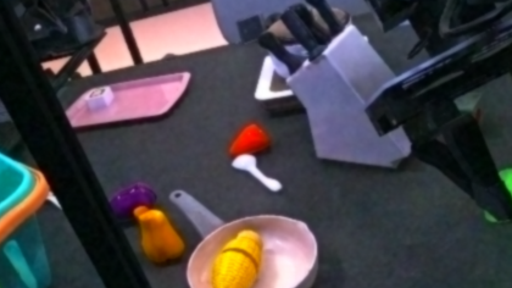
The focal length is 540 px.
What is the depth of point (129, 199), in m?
0.617
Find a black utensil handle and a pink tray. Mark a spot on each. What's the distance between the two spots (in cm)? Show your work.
Black utensil handle: pixel (290, 23), depth ≈ 54.2 cm
Pink tray: pixel (148, 97), depth ≈ 93.3 cm
Difference in the image plane ≈ 18.3 cm
Depth difference = 93.3 - 54.2 = 39.1 cm
Distance = √(difference in the image plane² + depth difference²) = √(18.3² + 39.1²) = 43.2 cm
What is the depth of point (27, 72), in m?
0.272
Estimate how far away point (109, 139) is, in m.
0.844
